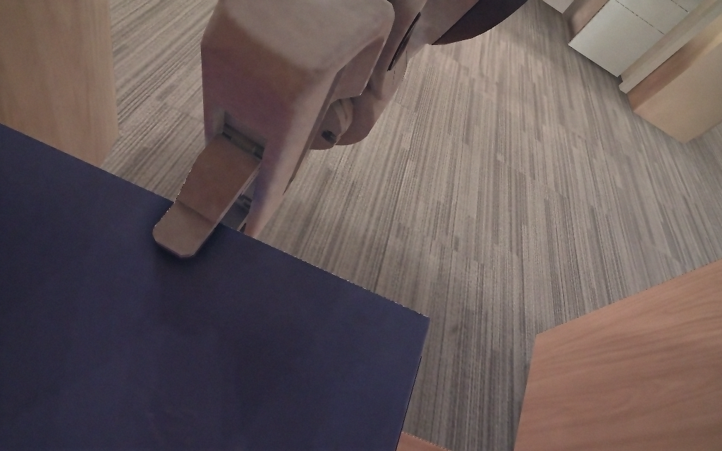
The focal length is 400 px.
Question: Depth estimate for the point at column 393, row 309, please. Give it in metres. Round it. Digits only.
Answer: 0.19

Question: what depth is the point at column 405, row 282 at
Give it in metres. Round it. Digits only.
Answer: 0.98

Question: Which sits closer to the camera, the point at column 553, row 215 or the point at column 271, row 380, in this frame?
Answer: point at column 271, row 380

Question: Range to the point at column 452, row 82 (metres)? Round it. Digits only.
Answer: 1.60

